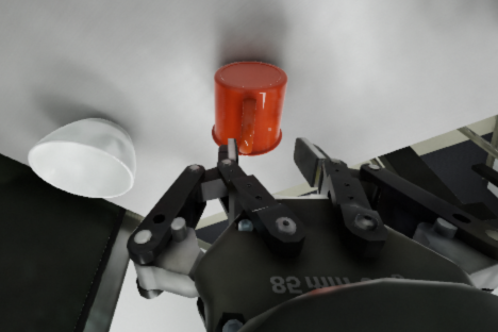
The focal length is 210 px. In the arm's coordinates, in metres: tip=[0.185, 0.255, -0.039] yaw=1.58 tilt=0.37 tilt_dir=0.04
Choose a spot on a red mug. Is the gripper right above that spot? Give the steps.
Red mug: pixel (261, 90)
Where the gripper would land: (256, 110)
Gap right in the image: about 0.003 m
Gap up in the image: about 0.020 m
Image right, in the arm's axes = (cos(yaw), sin(yaw)) = (cos(1.58), sin(1.58)) = (-0.009, 1.000)
Image up, in the arm's axes = (-sin(yaw), cos(yaw)) = (-1.000, -0.009)
Move = gap right * image right + gap up * image up = 0.003 * (-0.009, 1.000) + 0.020 * (-1.000, -0.009) = (-0.020, 0.003) m
New position = tip + move = (0.185, 0.255) + (-0.020, 0.003) = (0.165, 0.258) m
Distance to move = sqrt((-0.020)^2 + 0.003^2) = 0.02022 m
Lined up (within 0.02 m)? 0.02022 >= 0.02, so no
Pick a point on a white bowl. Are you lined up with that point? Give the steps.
White bowl: pixel (105, 149)
Where the gripper would land: (256, 110)
Gap right in the image: about -0.179 m
Gap up in the image: about -0.064 m
Image right, in the arm's axes = (cos(yaw), sin(yaw)) = (cos(1.58), sin(1.58)) = (-0.009, 1.000)
Image up, in the arm's axes = (-sin(yaw), cos(yaw)) = (-1.000, -0.009)
Move = gap right * image right + gap up * image up = -0.179 * (-0.009, 1.000) + (-0.064) * (-1.000, -0.009) = (0.066, -0.178) m
New position = tip + move = (0.185, 0.255) + (0.066, -0.178) = (0.251, 0.077) m
Distance to move = sqrt(0.066^2 + (-0.178)^2) = 0.190 m
Lined up (within 0.02 m)? 0.190 >= 0.02, so no
